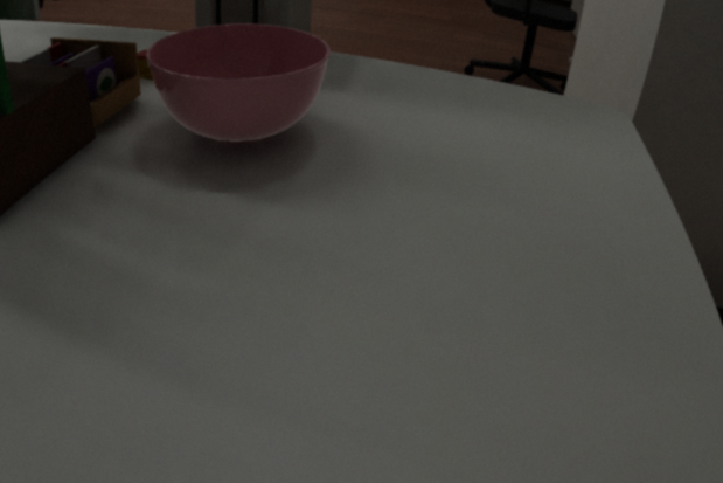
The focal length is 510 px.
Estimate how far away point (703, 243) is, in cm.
108.9
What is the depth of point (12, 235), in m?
0.296
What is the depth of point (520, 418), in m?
0.207
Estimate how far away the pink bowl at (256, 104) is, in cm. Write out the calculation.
True span ≈ 12.7 cm
Edge pixels: (154, 83), (321, 83)
Apparent span = 321 − 154 = 167 px
Distance from the camera = focal length × true span / apparent span = 510 × 12.7 / 167 = 38.8 cm
